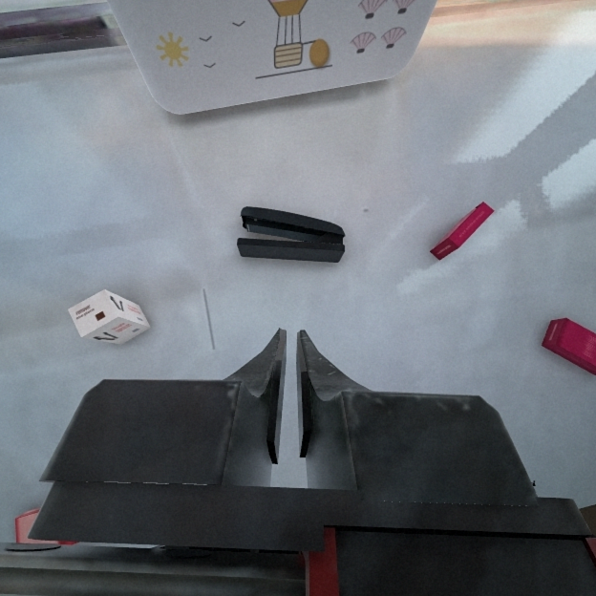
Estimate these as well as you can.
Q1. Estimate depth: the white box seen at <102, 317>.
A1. 22.0 cm

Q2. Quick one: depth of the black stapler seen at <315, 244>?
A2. 28.5 cm

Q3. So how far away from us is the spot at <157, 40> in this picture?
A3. 27.4 cm

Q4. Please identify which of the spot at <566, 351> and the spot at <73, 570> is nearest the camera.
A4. The spot at <73, 570>

